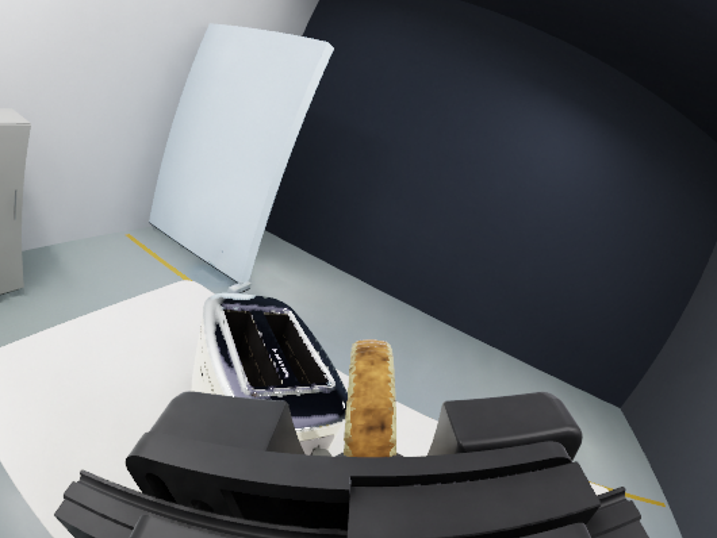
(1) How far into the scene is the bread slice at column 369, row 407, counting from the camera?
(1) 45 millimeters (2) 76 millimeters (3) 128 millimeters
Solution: (3)
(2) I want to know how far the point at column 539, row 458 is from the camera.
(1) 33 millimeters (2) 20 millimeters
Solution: (1)
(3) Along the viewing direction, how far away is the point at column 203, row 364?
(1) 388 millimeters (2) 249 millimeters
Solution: (1)
